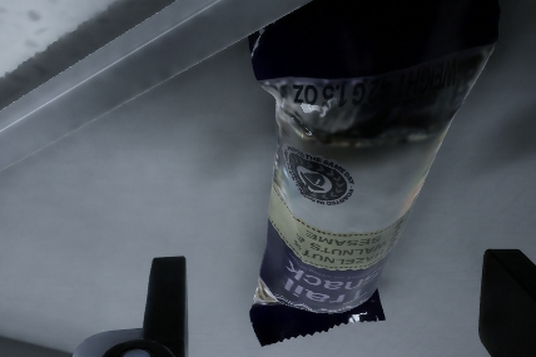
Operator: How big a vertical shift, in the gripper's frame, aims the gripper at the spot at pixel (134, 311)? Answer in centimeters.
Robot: down 6.5
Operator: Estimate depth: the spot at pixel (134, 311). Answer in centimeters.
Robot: 29.4
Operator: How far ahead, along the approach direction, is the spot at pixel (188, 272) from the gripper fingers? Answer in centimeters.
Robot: 8.4
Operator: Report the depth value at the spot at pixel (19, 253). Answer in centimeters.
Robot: 24.2
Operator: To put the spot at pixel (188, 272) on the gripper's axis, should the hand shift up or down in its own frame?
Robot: down
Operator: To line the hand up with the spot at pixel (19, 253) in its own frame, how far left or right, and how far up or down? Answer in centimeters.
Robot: left 8.5 and down 2.3
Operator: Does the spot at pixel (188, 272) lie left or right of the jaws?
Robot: left
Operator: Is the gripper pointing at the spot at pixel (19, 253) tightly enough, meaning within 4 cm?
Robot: No.
